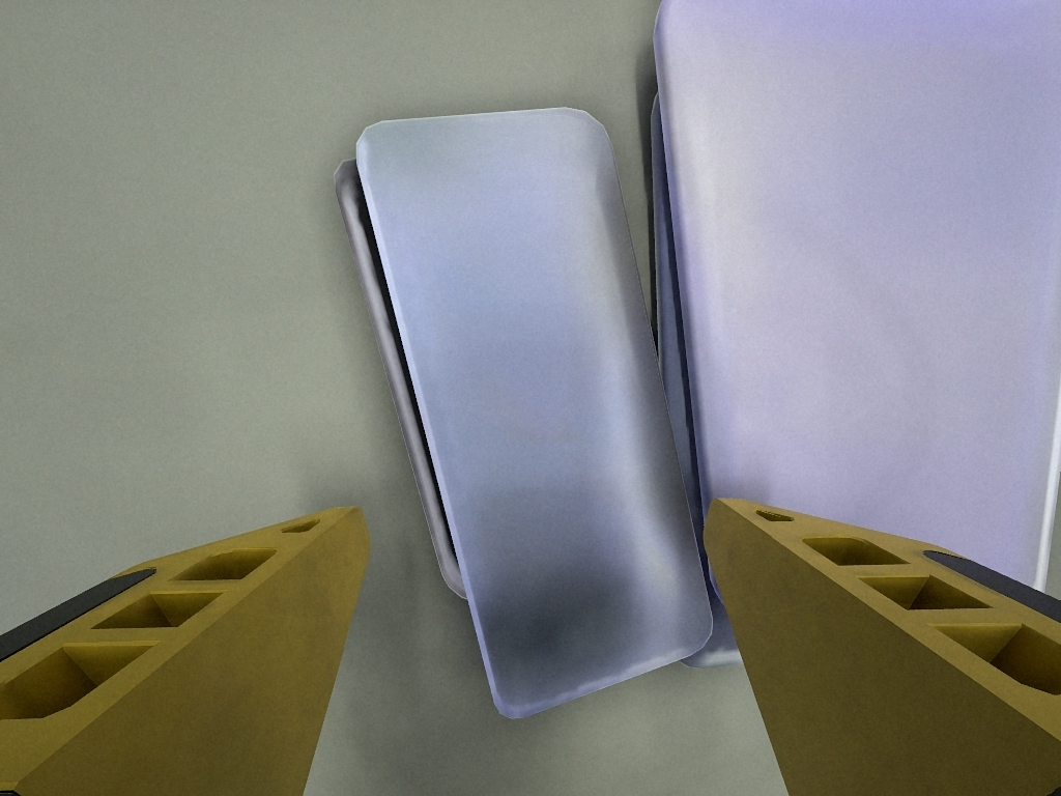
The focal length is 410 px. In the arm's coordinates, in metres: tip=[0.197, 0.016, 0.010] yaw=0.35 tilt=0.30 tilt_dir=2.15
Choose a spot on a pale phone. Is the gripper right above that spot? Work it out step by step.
Pale phone: pixel (515, 265)
Going straight down, the gripper lands at: (539, 489)
Error right in the picture ≈ -0.006 m
Error up in the picture ≈ 0.060 m
Picture right, in the arm's axes = (cos(yaw), sin(yaw)) = (cos(0.35), sin(0.35)) = (0.939, 0.343)
Picture up, in the arm's axes = (-sin(yaw), cos(yaw)) = (-0.343, 0.939)
Move = error right × picture right + error up × picture up = -0.006 × (0.939, 0.343) + 0.060 × (-0.343, 0.939) = (-0.026, 0.054) m
Goal = tip + move = (0.197, 0.016) + (-0.026, 0.054) = (0.171, 0.070) m
Length of the move = √((-0.026)² + 0.054²) = 0.060 m
Lined up (within 0.02 m)? 0.060 ≥ 0.02, so no
